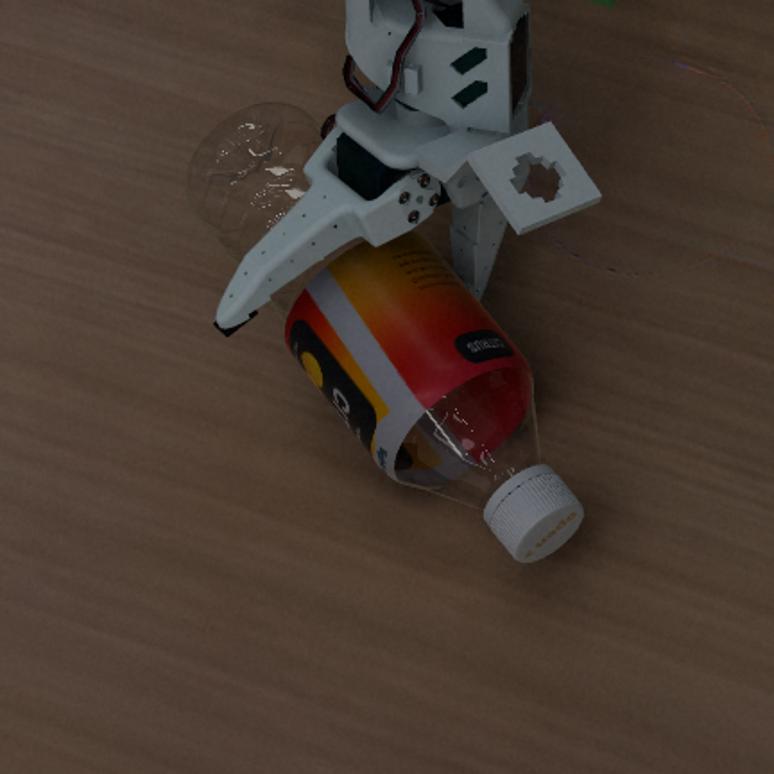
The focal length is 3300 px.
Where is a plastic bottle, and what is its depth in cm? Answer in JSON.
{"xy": [473, 389], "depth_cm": 119.7}
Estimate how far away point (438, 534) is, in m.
1.241
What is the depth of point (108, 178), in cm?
132.6
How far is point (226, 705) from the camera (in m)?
1.219
